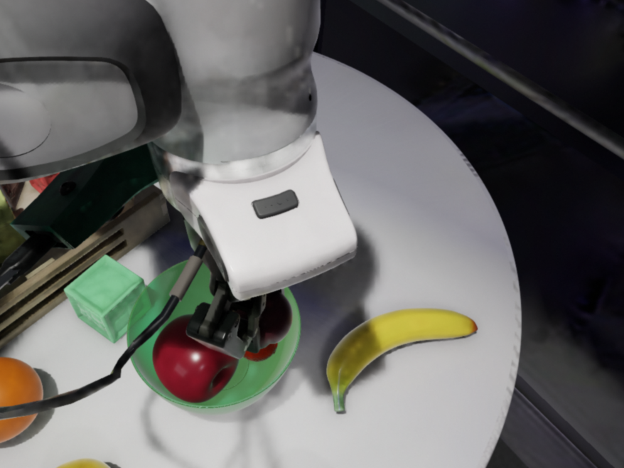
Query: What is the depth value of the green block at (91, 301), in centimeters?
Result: 50.7 cm
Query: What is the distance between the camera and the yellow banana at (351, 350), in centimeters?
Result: 51.0 cm
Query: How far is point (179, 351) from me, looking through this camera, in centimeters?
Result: 45.7 cm
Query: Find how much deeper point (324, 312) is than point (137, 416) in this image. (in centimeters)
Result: 8.6 cm
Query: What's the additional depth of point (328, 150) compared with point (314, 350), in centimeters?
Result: 19.9 cm
